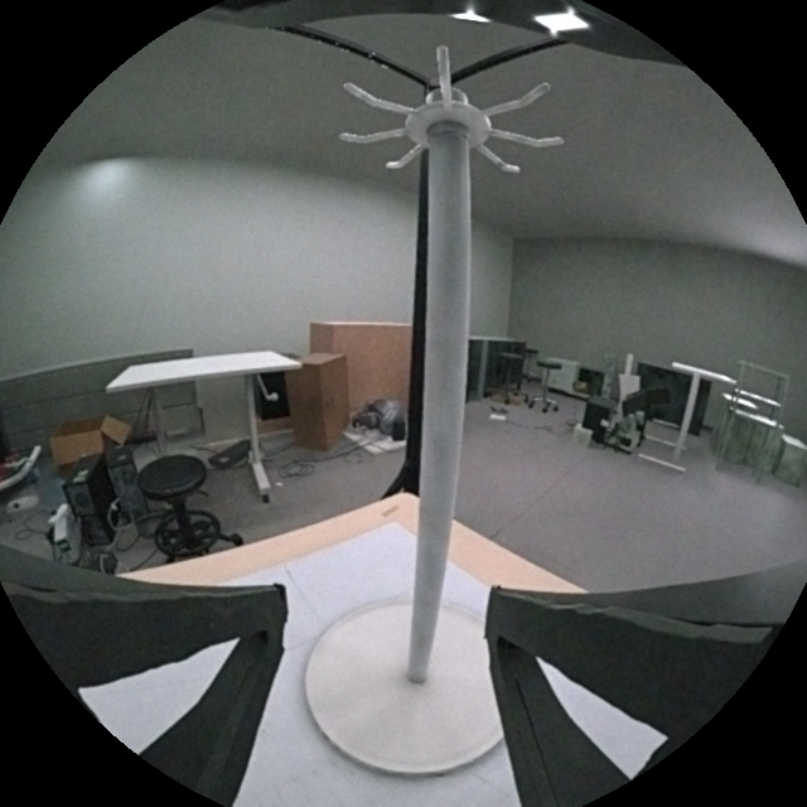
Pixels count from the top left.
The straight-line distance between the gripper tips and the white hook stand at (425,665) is 21.2 cm.
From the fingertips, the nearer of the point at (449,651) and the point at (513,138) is the point at (513,138).
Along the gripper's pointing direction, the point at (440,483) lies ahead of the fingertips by 7.8 cm.
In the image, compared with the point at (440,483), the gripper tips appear lower.
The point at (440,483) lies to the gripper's right.
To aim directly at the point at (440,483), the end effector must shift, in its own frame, up.
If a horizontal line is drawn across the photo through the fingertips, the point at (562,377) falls above it.
